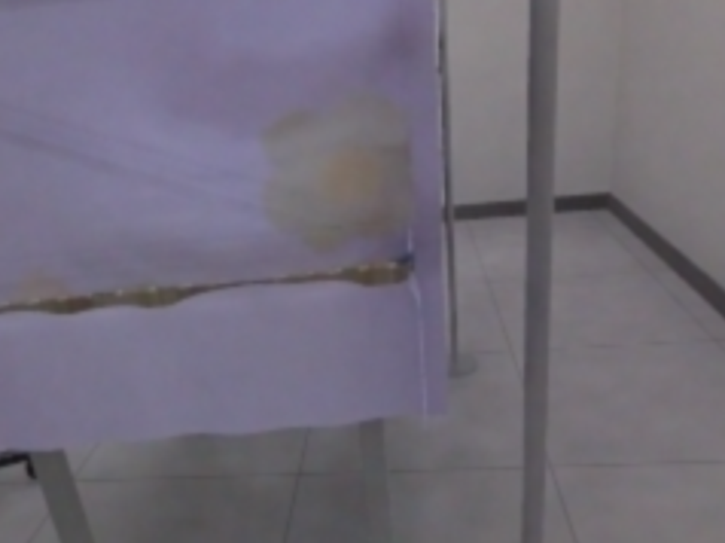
Query: Compute the depth of the surface at (315, 86) in camera coordinates. (Unit: mm) Digits only.
Result: 688
Query: is the surface at (546, 532) more distant from the lens than the surface at (309, 404)
Result: yep
Query: Which one is closer to the lens, the surface at (653, 489) or the surface at (211, 108), in this image?
Result: surface at (211, 108)
Query: need distance the surface at (546, 532) to the surface at (309, 404)
(Unit: mm) Digits only.
Result: 795
Query: Report the point-to-point distance between the surface at (211, 108) and the surface at (653, 489). (Unit: mm) Digits only.
Result: 1277
Query: More than 400 millimetres between the camera and the surface at (205, 154)?
Result: yep
Query: What's the straight distance from the surface at (315, 86) over to the surface at (205, 154) in mm? Digits only.
Result: 135
